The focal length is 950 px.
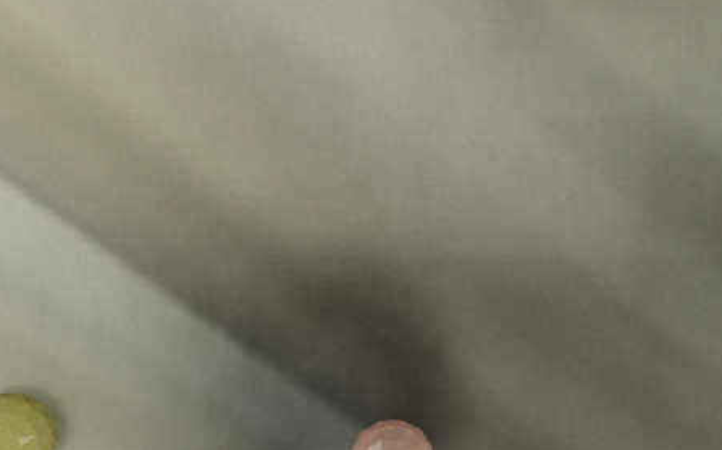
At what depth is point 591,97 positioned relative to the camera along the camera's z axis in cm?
11.6

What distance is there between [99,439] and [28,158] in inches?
1.56

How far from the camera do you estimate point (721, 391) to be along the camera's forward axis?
0.126 m

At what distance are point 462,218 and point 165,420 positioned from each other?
4.9 cm

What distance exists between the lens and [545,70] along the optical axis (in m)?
0.115

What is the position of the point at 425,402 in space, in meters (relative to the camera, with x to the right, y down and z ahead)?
(0.009, 0.024, 0.129)

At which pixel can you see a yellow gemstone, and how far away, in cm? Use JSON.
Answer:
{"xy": [2, 441], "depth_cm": 12.6}

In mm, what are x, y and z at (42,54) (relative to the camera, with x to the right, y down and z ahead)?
(-38, -21, 118)

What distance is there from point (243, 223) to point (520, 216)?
0.036 metres

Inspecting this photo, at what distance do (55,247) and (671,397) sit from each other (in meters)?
0.084

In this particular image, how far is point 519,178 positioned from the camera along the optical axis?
0.119m

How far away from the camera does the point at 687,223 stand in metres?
0.119

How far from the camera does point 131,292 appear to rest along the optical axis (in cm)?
12.6

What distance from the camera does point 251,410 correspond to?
0.130 m

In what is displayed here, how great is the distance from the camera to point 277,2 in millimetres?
115
